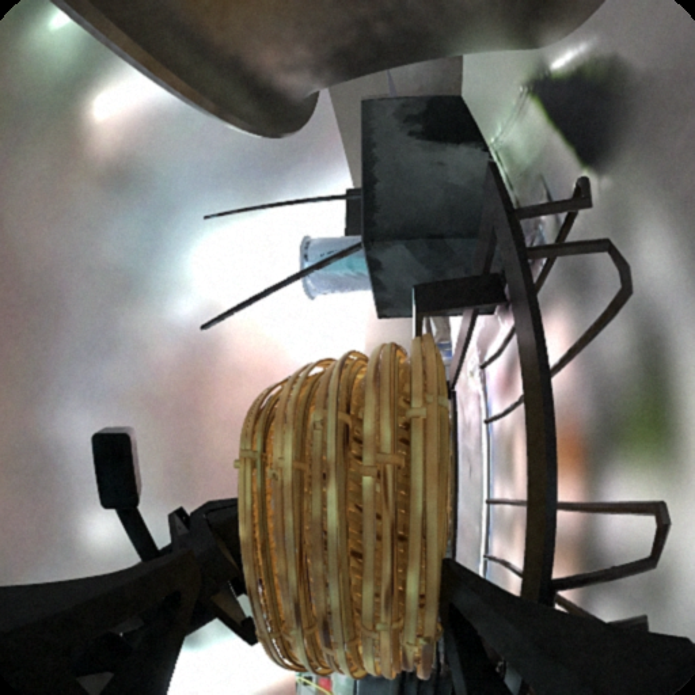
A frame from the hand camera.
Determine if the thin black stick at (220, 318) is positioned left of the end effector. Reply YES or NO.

YES

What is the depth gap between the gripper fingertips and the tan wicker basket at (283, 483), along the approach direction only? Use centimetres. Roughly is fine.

~1 cm

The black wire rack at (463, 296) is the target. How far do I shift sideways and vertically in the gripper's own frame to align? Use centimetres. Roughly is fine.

5 cm right, then 8 cm up

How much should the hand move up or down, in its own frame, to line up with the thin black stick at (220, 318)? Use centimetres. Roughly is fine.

8 cm up

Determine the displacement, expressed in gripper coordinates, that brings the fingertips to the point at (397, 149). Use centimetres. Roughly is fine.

4 cm right, then 20 cm up, then 13 cm forward

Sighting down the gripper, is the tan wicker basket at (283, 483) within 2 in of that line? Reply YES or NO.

YES

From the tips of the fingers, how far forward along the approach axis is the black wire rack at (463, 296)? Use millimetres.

~30 mm

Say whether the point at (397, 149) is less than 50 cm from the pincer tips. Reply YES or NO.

YES

